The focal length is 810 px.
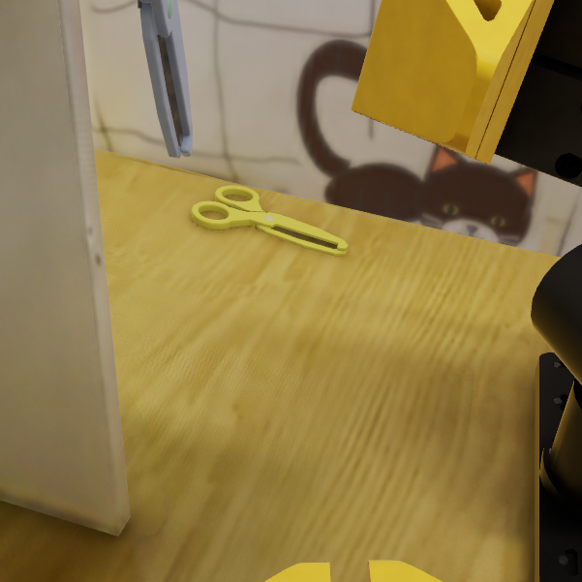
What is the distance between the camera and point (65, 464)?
0.384 m

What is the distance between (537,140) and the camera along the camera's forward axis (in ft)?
0.624

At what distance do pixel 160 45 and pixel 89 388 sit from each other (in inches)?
6.13

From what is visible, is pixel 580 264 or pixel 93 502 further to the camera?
pixel 93 502

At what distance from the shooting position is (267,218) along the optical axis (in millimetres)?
636

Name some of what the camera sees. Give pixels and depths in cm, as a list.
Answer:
- yellow scissors [291, 229]: 63.0 cm

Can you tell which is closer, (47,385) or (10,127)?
(10,127)

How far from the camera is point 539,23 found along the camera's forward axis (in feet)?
0.474

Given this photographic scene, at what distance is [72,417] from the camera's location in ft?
1.190

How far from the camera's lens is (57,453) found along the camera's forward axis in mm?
381

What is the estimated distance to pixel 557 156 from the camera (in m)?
0.190

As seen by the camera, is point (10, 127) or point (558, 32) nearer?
point (558, 32)

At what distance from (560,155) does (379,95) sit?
0.070m

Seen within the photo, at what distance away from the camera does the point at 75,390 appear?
0.352 m

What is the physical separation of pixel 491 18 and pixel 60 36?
0.571 feet

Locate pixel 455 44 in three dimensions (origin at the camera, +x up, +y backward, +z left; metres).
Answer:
(0.036, -0.118, -0.024)

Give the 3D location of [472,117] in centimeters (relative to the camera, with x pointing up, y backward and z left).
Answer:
(2.5, -11.6, -2.6)

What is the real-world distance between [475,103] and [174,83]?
18.3 cm
